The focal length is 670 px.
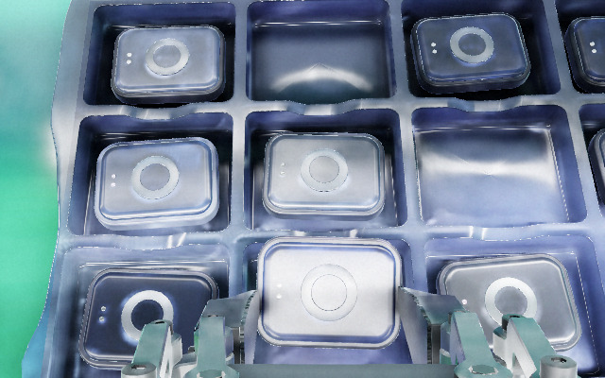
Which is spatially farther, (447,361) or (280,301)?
(280,301)

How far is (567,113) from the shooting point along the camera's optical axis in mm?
289

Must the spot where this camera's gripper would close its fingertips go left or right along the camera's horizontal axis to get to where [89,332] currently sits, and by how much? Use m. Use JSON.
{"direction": "left", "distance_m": 0.090}

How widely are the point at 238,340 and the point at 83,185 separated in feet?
0.462

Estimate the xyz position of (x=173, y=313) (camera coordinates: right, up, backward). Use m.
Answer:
(-0.049, -0.048, -0.257)

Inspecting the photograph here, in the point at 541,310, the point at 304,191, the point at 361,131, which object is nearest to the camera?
the point at 541,310

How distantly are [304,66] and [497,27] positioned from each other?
0.091 metres

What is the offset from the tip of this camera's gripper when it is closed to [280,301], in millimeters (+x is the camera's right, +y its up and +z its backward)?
(-17, -1, 5)

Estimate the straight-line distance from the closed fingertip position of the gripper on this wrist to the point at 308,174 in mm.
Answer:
60

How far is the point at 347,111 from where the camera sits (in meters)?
0.293

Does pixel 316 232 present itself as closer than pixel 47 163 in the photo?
Yes

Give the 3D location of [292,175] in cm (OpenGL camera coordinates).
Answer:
(-0.4, 0.6, -28.1)

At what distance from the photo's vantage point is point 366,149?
285 millimetres

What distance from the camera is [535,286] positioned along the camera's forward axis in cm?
26.0

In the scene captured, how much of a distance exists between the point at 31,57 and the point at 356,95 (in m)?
0.162

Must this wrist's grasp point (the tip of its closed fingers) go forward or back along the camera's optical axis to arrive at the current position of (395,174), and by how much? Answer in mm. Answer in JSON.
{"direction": "forward", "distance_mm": 53}

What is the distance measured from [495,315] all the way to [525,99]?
0.098 m

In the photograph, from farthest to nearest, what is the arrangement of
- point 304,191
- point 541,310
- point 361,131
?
point 361,131, point 304,191, point 541,310

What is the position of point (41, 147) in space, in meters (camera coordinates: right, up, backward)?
(-0.121, 0.019, -0.311)

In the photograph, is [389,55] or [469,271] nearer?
[469,271]

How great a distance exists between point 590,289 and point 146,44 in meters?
0.219

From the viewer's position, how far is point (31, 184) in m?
0.303

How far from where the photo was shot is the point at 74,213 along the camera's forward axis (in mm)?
278

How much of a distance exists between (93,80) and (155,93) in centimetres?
3.2

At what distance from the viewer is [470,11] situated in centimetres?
32.5

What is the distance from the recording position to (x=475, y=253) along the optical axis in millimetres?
278

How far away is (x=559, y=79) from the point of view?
29.7 cm
